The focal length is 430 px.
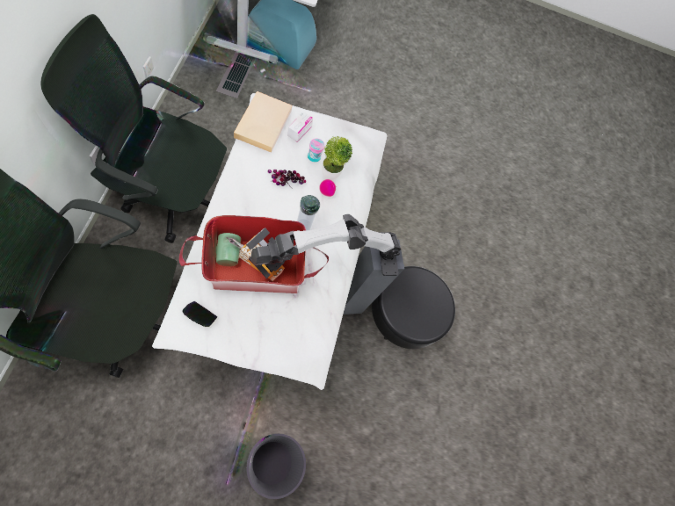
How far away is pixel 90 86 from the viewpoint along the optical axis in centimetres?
176.8

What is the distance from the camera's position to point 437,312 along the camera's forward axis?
236.8 cm

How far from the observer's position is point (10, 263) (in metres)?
1.51

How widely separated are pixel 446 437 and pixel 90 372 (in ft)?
6.05

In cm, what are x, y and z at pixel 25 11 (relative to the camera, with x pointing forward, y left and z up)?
(146.5, 106.0, 81.9)

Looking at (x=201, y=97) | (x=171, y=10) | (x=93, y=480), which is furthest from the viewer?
(x=201, y=97)

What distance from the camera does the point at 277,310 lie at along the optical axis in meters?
1.67

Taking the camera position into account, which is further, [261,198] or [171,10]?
[171,10]

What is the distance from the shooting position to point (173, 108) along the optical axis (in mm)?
2787

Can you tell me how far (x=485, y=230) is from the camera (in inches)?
115.09

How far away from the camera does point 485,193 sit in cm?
305.1

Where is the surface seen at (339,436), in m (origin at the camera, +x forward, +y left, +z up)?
(2.214, -0.011, -0.940)

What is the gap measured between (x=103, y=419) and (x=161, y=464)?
345mm

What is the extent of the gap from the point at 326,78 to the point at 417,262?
1526 millimetres

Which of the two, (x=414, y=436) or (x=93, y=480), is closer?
(x=93, y=480)

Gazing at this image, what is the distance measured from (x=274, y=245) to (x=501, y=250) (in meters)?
1.92

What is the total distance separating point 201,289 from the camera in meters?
1.64
